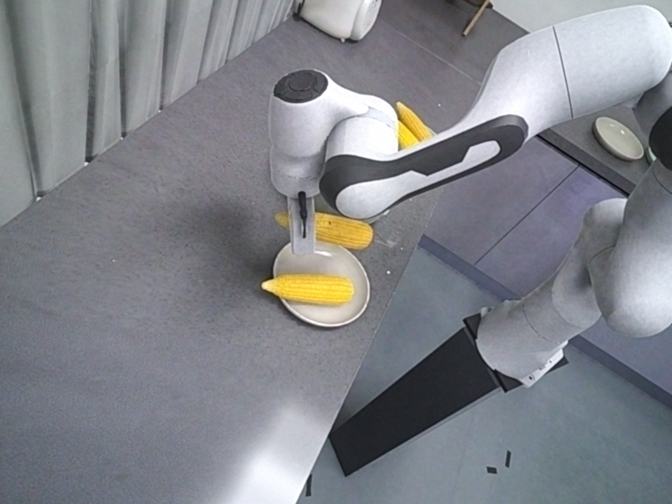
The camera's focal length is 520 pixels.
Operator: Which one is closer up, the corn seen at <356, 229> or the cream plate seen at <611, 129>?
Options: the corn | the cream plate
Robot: the corn
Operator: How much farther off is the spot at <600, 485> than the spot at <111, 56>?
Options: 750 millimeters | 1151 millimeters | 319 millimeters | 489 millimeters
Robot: 1151 millimeters
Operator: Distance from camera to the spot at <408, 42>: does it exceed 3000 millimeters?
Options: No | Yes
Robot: No
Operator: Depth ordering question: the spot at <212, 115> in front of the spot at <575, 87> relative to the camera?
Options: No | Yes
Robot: No
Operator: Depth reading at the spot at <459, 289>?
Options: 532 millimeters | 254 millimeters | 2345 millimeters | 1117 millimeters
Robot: 2345 millimeters
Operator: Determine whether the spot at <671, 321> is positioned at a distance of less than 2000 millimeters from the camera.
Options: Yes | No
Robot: Yes
